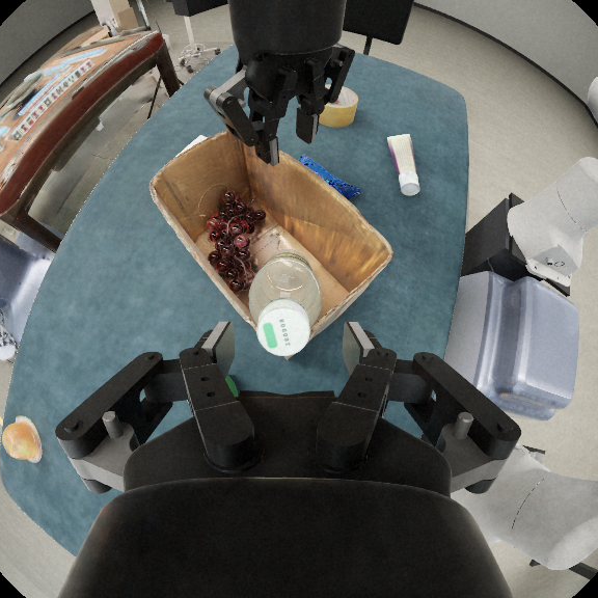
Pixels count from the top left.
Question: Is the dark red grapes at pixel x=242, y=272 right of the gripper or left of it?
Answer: left

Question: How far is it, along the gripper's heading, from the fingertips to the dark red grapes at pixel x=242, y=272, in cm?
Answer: 22.9 cm

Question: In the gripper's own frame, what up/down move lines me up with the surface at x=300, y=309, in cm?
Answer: 1.1 cm up

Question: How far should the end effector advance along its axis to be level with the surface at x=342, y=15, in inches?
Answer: 0.3 in

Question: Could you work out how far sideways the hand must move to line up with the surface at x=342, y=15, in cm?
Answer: 3.3 cm right

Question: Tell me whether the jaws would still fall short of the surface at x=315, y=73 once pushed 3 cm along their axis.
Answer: yes

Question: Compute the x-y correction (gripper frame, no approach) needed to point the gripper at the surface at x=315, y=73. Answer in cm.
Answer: 2.0 cm right, 18.2 cm up

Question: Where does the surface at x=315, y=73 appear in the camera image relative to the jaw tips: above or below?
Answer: above

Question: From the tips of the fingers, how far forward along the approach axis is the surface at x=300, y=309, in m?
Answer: 0.020 m

